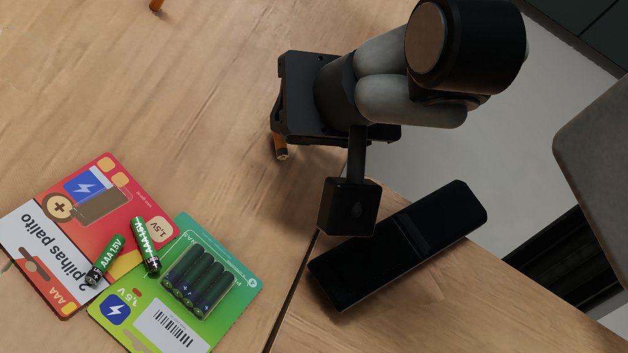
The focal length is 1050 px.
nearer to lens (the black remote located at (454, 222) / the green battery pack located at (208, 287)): The green battery pack.
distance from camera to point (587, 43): 247.5 centimetres.
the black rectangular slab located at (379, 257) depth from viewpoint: 87.2 centimetres.
